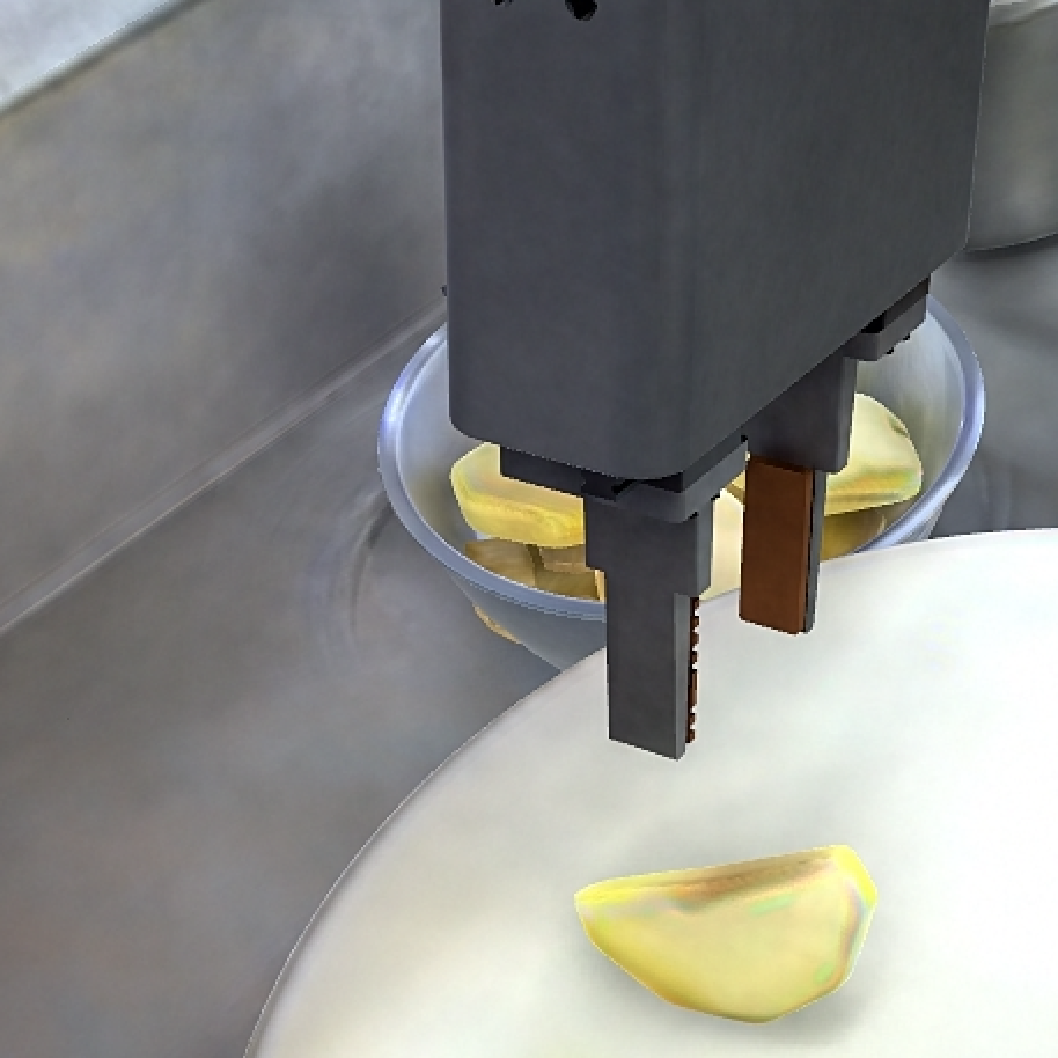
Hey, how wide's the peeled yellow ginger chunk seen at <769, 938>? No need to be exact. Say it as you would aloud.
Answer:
four centimetres
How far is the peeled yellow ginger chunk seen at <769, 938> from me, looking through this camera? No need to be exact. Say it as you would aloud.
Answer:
fifty-two centimetres
